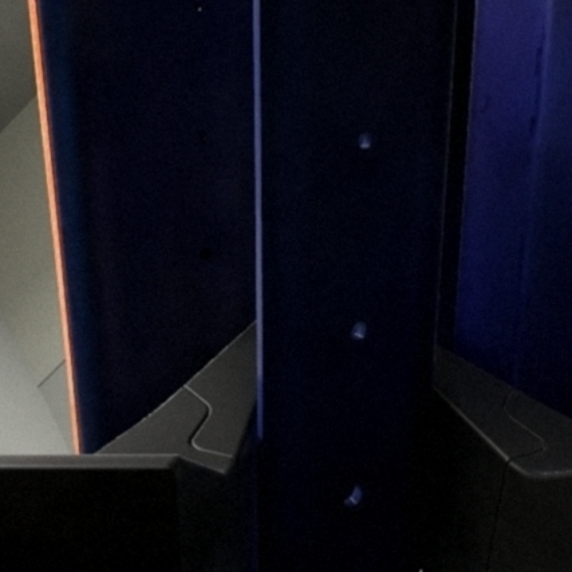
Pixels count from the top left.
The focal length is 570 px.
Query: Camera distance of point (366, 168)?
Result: 2.4 inches
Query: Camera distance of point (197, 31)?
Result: 3.8 inches
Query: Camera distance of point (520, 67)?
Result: 4.3 inches
